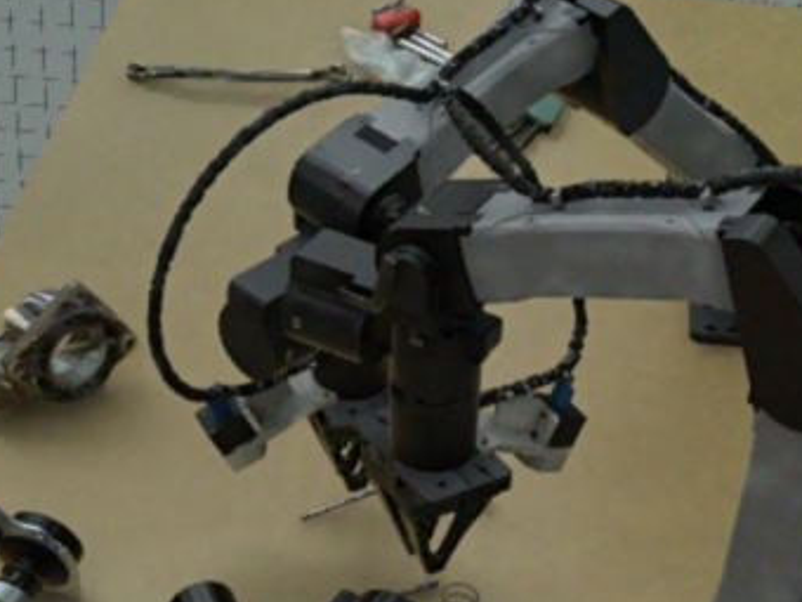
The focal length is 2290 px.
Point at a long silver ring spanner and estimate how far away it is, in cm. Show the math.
Location: (274, 76)
Opposite edges: (127, 73), (351, 73)
Size in pixels = 351 − 127 = 224 px
Real size ≈ 21.2 cm
Depth = focal length × real size ÷ size in pixels = 2290 × 21.2 ÷ 224 = 216.7 cm
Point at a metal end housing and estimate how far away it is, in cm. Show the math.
Location: (88, 324)
Opposite edges: (4, 324), (82, 398)
Size in pixels = √((82 − 4)² + (398 − 324)²) = 108 px
Real size ≈ 8.3 cm
Depth = focal length × real size ÷ size in pixels = 2290 × 8.3 ÷ 108 = 176.0 cm
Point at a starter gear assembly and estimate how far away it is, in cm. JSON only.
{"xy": [48, 548], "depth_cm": 158.2}
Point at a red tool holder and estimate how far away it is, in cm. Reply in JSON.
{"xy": [432, 50], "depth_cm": 225.7}
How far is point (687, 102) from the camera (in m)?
1.773
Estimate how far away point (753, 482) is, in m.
1.349
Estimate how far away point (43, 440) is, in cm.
175.9
